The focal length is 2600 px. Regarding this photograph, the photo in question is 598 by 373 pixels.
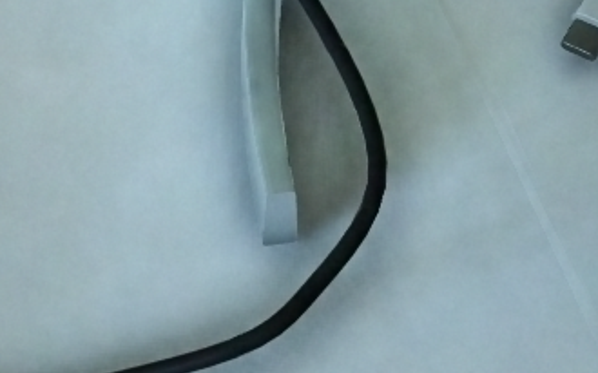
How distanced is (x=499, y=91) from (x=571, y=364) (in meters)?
0.063

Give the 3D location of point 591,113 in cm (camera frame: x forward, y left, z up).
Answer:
(53.0, -5.9, 1.5)

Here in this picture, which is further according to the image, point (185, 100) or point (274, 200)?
point (185, 100)

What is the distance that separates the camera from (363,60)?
53.5cm

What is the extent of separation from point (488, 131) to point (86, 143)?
8.1 cm

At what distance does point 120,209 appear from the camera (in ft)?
1.691

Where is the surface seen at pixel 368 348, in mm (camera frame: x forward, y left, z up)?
(501, -13, -31)

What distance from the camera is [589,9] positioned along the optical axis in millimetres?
536

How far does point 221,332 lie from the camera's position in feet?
1.647

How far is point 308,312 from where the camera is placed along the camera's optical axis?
0.505 m

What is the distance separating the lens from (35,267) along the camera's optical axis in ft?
1.667

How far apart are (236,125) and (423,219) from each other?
0.043 m

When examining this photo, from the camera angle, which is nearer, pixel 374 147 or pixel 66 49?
pixel 374 147

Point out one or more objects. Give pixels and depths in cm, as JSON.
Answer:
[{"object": "black cable", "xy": [319, 277], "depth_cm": 48.4}]

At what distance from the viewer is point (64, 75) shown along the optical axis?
531mm

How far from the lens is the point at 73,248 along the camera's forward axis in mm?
510

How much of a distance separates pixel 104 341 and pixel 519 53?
0.107 m
